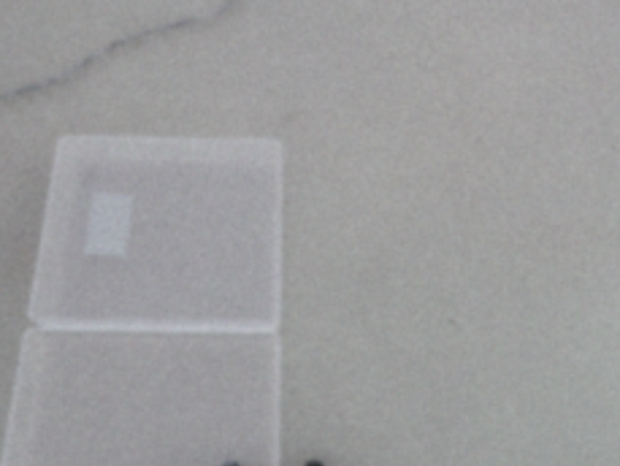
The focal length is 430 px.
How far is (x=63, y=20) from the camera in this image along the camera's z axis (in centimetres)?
26.1

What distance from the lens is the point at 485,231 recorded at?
0.22 m

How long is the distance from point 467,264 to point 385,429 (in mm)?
89

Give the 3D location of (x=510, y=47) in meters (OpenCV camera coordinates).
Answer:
(0.110, -0.096, 0.276)

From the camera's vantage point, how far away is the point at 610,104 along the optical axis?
0.26 m

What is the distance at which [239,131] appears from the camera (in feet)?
0.78

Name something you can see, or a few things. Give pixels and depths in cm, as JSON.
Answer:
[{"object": "translucent case", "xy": [163, 250], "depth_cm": 20.0}]

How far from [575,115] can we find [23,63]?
0.30 m

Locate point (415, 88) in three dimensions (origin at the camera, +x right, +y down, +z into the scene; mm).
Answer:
(55, -71, 258)

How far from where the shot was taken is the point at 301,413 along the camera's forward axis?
0.17 m

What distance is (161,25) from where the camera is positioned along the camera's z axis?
0.869 ft

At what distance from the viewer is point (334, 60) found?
0.26m

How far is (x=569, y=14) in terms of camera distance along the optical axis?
0.955 feet
